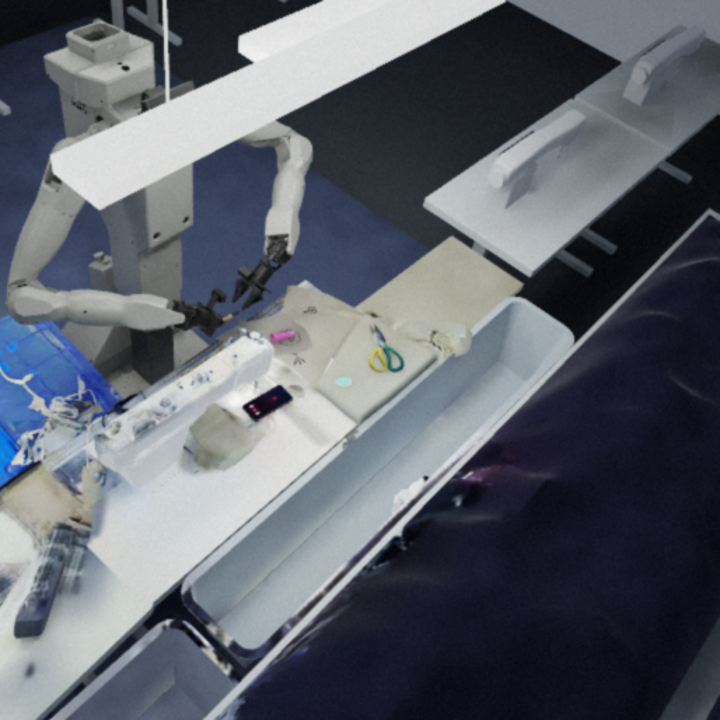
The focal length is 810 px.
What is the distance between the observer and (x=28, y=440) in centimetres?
261.4

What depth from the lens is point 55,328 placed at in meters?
2.946

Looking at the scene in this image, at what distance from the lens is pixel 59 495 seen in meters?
2.273

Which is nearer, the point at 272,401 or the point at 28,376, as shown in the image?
the point at 272,401

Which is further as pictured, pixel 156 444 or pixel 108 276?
pixel 108 276

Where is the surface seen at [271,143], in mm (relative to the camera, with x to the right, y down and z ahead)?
(-303, -735, 2761)

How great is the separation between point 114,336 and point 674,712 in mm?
2274

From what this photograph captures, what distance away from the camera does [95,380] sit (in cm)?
282.8

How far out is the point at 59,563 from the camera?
211.7cm

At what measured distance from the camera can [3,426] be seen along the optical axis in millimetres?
2651

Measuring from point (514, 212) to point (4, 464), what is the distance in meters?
2.214

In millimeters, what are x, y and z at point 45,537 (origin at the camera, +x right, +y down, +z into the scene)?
(-867, 488, 2187)

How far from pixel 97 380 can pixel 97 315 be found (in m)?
0.581

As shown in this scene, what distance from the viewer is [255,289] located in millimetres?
2563

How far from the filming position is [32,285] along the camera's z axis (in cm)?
228.9

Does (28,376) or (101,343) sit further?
(101,343)

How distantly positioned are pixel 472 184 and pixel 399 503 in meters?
1.589
